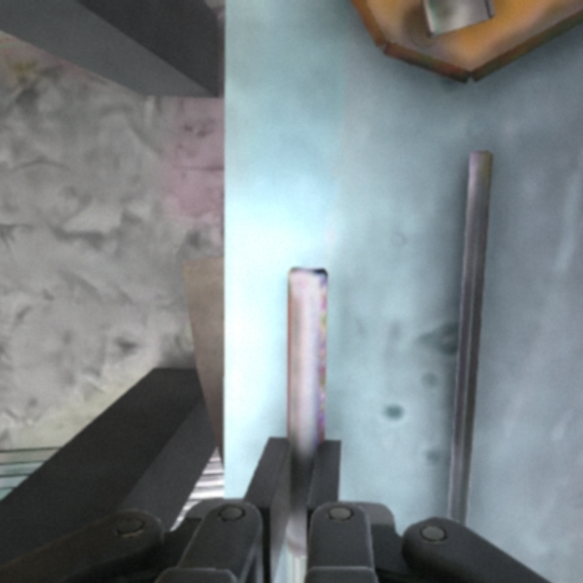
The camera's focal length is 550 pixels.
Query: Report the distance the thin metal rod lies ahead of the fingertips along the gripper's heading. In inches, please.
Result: About 0.3 inches.
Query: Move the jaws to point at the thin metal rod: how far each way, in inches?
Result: Right 1.8 inches, up 0.1 inches.
